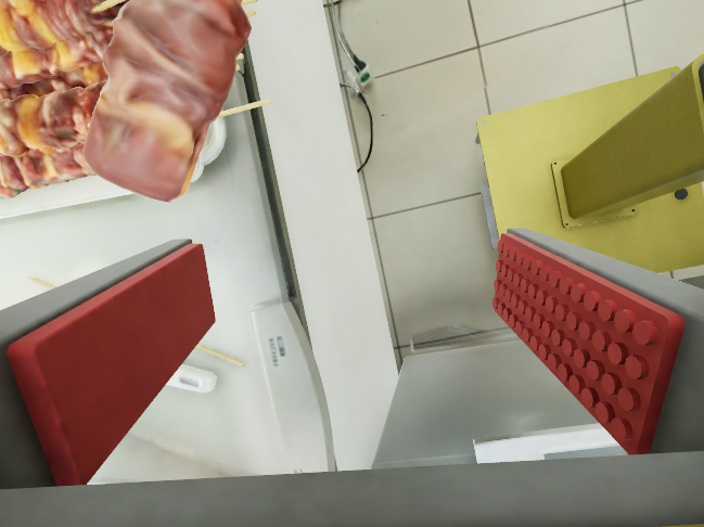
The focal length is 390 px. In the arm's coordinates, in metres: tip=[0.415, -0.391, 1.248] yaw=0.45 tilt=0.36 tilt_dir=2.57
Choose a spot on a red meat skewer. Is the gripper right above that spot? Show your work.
Red meat skewer: at (21, 27)
Where the gripper would land: (422, 274)
Gap right in the image ≈ -0.315 m
Gap up in the image ≈ 0.221 m
Image right, in the arm's axes = (cos(yaw), sin(yaw)) = (cos(0.45), sin(0.45)) = (0.900, 0.435)
Image up, in the arm's axes = (-sin(yaw), cos(yaw)) = (-0.435, 0.900)
Move = gap right * image right + gap up * image up = -0.315 * (0.900, 0.435) + 0.221 * (-0.435, 0.900) = (-0.380, 0.062) m
Goal = tip + move = (0.415, -0.391) + (-0.380, 0.062) = (0.035, -0.329) m
Distance to move = sqrt((-0.380)^2 + 0.062^2) = 0.385 m
Lined up (within 0.02 m)? 0.385 >= 0.02, so no
